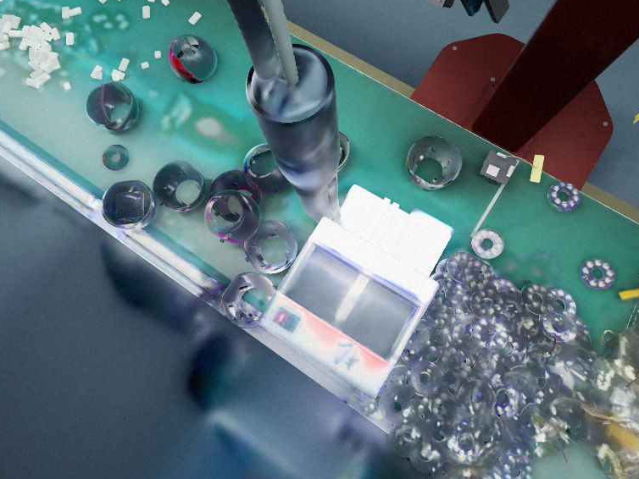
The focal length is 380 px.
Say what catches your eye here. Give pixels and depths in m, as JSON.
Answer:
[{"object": "dark grey tapered cylinder", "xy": [297, 79], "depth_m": 0.178}, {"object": "rounded open shell", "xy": [111, 96], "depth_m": 0.586}, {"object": "white machine", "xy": [378, 304], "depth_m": 0.383}]

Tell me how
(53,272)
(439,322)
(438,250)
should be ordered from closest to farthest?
(438,250) → (439,322) → (53,272)

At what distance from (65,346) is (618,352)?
2.362 feet

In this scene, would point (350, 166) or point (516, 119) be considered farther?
point (516, 119)

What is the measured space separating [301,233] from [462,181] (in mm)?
240

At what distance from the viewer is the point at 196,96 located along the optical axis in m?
0.591

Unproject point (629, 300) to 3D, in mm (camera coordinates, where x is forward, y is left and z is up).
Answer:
(492, -402, -80)

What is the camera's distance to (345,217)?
16.83 inches

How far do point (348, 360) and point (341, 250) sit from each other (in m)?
0.103

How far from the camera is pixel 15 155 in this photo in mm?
593

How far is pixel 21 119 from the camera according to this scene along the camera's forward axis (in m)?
0.605

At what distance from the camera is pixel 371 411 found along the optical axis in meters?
0.481

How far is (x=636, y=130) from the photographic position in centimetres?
133.5

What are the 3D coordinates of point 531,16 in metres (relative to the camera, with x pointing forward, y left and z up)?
(1.445, -0.811, 0.852)

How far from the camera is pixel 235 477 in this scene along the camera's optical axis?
1.609 feet

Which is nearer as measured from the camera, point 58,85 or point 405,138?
point 405,138

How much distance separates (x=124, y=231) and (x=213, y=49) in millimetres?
319

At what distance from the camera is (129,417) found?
51.4 cm
